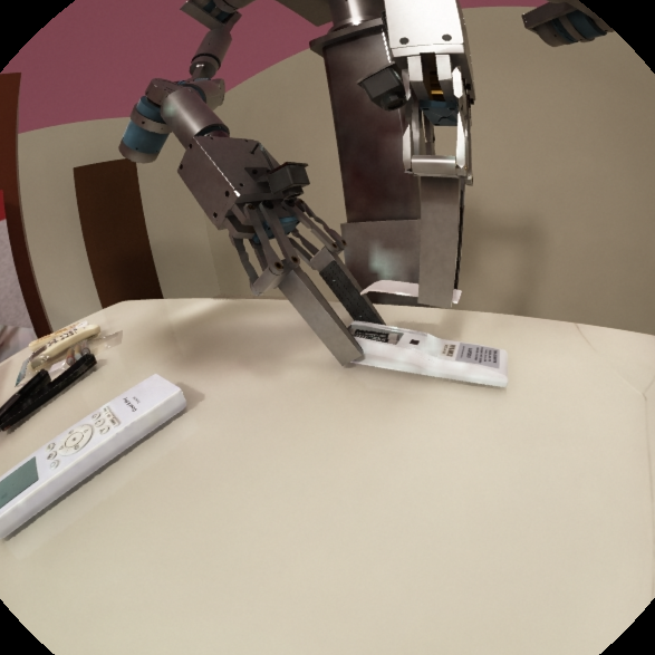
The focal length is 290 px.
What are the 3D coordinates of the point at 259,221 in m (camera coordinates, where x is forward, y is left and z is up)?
(0.198, 0.050, 0.078)

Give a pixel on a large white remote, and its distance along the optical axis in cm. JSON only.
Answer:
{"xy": [36, 477], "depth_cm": 9.7}

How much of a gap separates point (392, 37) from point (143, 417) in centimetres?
27.4

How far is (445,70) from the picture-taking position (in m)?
0.096

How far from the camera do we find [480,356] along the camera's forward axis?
183 millimetres

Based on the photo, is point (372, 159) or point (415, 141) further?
point (372, 159)

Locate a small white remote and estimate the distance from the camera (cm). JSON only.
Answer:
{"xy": [452, 355], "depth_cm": 19.1}

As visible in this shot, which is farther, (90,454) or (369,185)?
(369,185)

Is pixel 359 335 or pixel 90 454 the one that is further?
pixel 359 335

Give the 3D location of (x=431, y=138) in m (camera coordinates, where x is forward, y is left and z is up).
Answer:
(0.160, -0.071, 0.130)

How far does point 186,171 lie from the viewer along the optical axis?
20.5 centimetres

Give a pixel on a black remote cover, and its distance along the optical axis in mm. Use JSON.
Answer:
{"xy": [64, 384], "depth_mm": 231}

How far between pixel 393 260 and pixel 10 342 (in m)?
1.059

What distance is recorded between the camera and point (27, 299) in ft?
1.922

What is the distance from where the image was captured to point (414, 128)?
0.132 metres

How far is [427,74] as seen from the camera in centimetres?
11.2

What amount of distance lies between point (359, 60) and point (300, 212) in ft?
1.050

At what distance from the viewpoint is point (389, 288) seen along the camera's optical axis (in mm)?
199

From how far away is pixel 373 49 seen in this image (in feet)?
0.939

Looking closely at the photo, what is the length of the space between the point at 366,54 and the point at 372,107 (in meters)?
0.098
